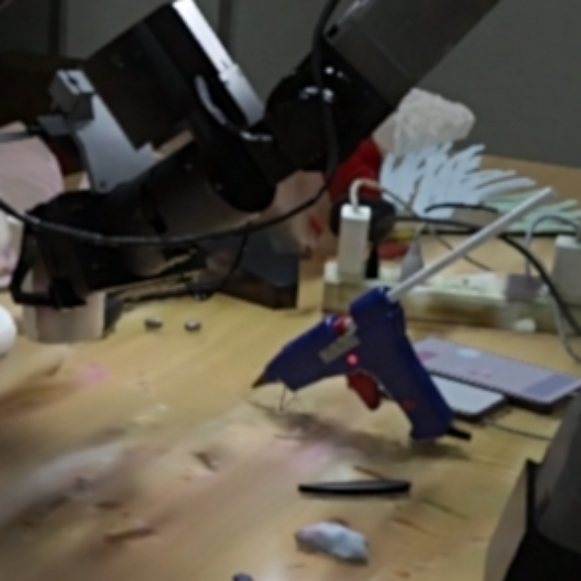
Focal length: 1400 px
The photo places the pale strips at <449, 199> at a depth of 1666 millimetres.
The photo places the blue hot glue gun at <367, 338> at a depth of 962 millimetres.
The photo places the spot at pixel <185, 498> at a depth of 856 millimetres.
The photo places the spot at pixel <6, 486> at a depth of 850 millimetres.
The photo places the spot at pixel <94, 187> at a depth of 862 millimetres.
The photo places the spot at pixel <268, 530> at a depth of 823 millimetres.
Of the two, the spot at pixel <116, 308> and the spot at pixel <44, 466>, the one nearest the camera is the spot at pixel <44, 466>.
